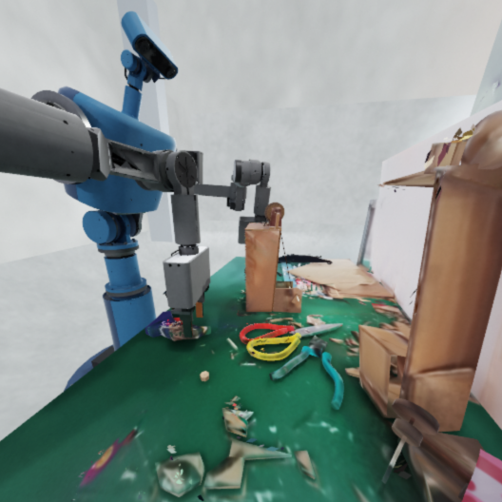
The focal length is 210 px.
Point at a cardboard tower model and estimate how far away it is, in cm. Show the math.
Position in the image: (268, 243)
Edge pixels: (273, 202), (273, 311)
Size in the image = 311 - 202 = 109 px
Actual size ≈ 27.5 cm
Depth = focal length · actual size / size in the image = 210 · 27.5 / 109 = 53.0 cm
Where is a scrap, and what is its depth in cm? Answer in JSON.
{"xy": [183, 467], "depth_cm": 22.9}
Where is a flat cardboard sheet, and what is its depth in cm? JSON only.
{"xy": [355, 275], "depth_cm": 82.0}
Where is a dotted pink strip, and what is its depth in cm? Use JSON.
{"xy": [494, 497], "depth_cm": 18.0}
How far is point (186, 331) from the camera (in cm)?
41.7
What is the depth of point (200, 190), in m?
0.944
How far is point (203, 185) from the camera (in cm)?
93.2
